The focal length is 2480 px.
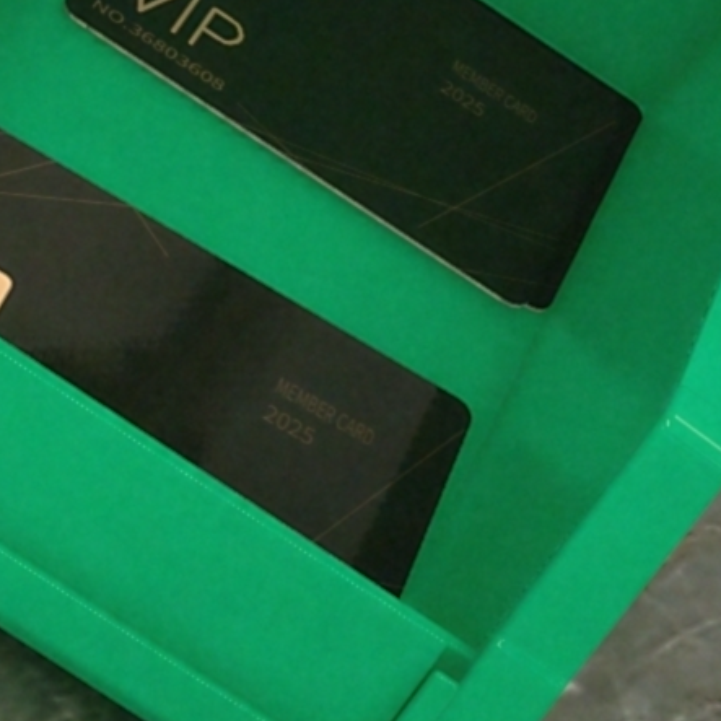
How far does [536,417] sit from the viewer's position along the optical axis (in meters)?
0.345

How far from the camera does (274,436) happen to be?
35.5 cm

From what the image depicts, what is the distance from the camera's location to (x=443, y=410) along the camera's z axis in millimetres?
371

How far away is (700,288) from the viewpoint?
306mm

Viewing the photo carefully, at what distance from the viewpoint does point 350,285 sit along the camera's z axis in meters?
0.378

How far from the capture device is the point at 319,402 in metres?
0.362

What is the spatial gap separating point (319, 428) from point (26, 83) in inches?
2.70

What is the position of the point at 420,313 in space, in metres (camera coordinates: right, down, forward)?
(0.009, -0.007, 0.381)

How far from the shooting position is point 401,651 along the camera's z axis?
295 mm

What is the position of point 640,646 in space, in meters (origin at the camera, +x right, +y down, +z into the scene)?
(0.042, 0.042, 0.368)

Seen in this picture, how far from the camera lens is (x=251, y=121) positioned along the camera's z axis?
1.258 feet

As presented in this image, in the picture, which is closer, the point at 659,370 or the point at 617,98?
the point at 659,370

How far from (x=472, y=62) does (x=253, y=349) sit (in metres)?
0.077

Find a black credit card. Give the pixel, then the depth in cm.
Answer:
[428,124], 39.9 cm

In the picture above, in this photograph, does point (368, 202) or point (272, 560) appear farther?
point (368, 202)

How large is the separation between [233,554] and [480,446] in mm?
86

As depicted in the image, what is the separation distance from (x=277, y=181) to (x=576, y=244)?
0.052m

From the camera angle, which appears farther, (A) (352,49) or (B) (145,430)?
(A) (352,49)
